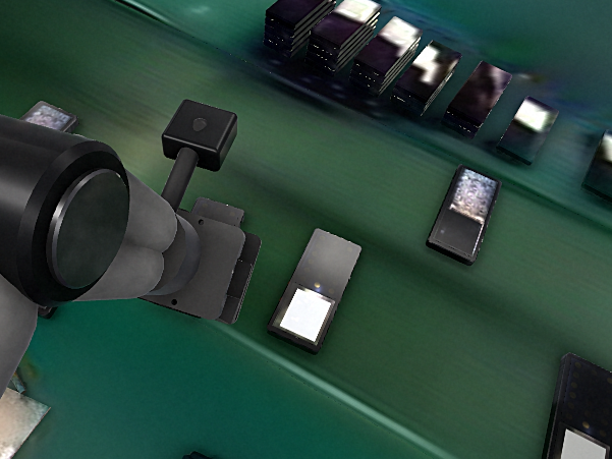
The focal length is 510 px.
Prompt: Could you estimate how far the black phone at (568,442) is from the camera in cm? Return JSON.
Response: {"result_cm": 44.7}

Prompt: Could you estimate how far the spot at pixel (295,370) is from the camera in cm? Return JSON.
Response: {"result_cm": 45.9}

Prompt: Could you estimate how far the spot at pixel (6,339) is from the camera in cm? Return JSON.
Response: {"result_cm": 16.2}

